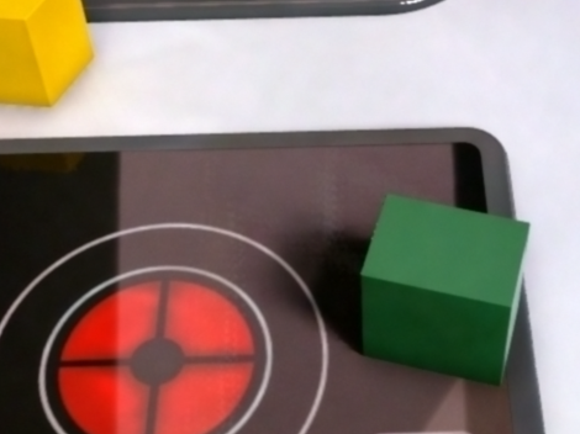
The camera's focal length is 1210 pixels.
Prompt: From this vantage point, how far off is the green block near (411, 281), in m?
Response: 0.292 m

Prompt: Could you tell me the width of the green block near (411, 281), in m?
Response: 0.039 m

Prompt: Looking at this photo, what's the depth of the yellow block near (30, 63), in m?
Response: 0.372 m

